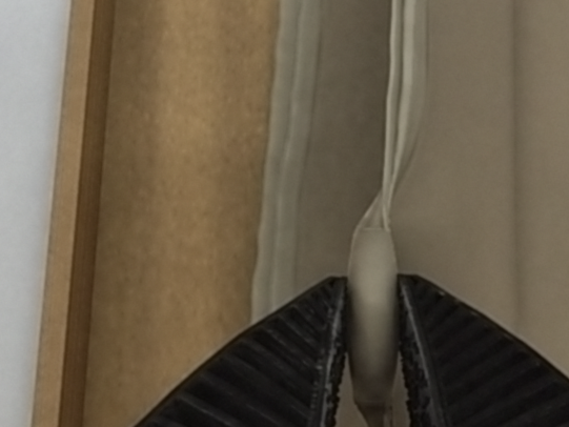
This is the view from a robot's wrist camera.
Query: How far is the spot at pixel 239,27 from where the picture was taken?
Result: 22 centimeters
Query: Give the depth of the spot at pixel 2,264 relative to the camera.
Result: 23 centimeters
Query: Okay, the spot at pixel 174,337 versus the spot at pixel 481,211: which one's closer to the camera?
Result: the spot at pixel 481,211
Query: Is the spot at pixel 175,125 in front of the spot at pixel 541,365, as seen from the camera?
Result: nope
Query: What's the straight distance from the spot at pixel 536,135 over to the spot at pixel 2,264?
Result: 19 centimeters
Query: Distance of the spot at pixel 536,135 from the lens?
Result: 19 centimeters
